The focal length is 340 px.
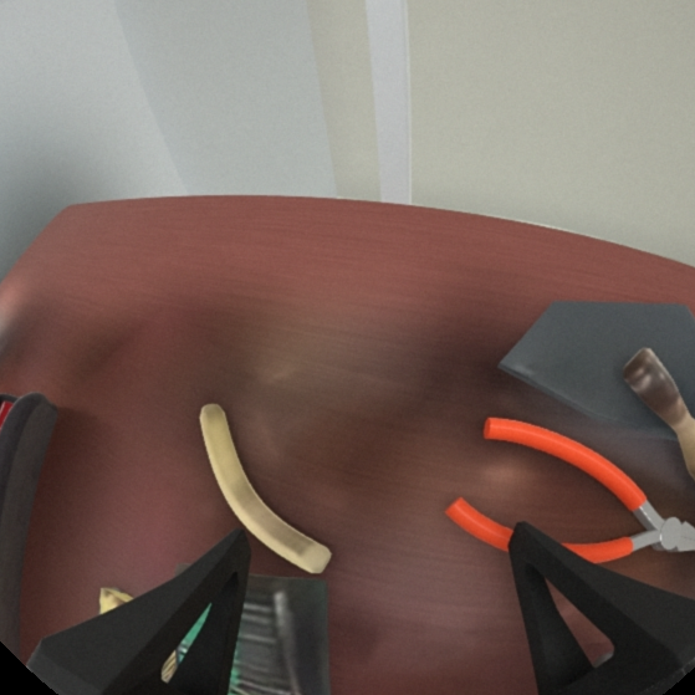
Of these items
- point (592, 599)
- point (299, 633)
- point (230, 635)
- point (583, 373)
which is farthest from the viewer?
point (583, 373)

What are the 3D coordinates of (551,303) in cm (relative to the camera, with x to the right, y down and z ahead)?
(10.7, -2.1, 15.2)

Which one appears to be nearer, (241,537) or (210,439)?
(241,537)

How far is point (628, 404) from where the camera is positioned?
0.116 metres

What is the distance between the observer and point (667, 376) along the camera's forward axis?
10.0cm

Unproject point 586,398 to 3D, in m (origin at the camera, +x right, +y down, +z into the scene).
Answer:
(0.106, 0.026, 0.124)

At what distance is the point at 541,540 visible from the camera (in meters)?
0.078

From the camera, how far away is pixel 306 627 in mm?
94

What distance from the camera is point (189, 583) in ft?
0.206

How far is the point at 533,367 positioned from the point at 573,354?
0.075ft

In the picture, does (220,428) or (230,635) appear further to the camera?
(220,428)

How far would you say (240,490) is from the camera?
120 mm

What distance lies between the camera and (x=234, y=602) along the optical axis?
8.0 cm

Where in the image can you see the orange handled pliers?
[592,464]

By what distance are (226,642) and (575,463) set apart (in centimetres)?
14.1

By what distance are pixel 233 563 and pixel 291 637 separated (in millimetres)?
46

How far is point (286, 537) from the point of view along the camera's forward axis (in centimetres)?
10.9

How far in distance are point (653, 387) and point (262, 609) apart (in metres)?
0.182

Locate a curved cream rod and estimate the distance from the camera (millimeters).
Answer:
(313, 557), 104 millimeters
